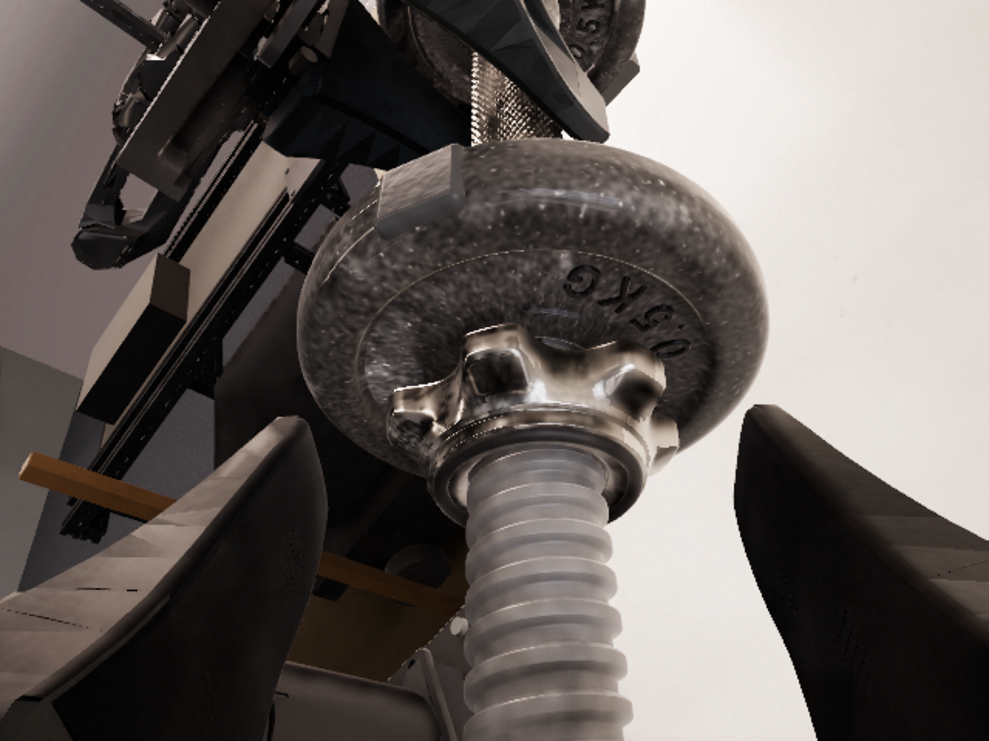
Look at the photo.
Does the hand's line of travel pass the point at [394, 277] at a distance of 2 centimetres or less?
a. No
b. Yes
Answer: a
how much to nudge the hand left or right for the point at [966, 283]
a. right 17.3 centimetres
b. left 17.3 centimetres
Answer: a
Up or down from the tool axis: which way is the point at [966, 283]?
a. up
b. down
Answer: b
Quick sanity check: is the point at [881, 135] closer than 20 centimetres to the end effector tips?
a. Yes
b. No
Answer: b
